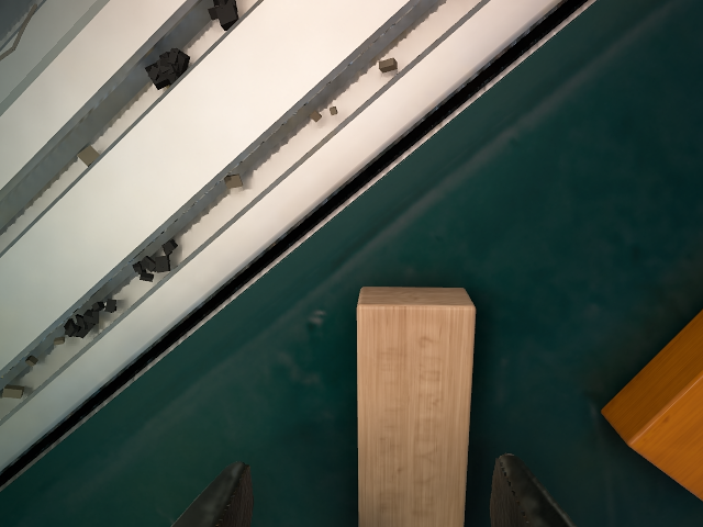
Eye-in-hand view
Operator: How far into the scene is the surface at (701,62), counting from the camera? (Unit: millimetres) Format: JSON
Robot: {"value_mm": 91}
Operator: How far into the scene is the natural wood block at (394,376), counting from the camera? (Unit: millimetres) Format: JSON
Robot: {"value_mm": 97}
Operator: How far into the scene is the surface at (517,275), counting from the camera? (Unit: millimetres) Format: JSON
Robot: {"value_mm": 105}
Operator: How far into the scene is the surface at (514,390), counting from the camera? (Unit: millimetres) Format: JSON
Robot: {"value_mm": 111}
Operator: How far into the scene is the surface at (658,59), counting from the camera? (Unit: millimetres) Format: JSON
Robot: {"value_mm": 92}
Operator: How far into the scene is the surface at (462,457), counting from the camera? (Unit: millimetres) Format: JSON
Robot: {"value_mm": 100}
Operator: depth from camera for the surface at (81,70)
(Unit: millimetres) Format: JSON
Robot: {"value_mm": 101}
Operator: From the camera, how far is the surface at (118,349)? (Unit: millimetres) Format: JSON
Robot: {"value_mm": 117}
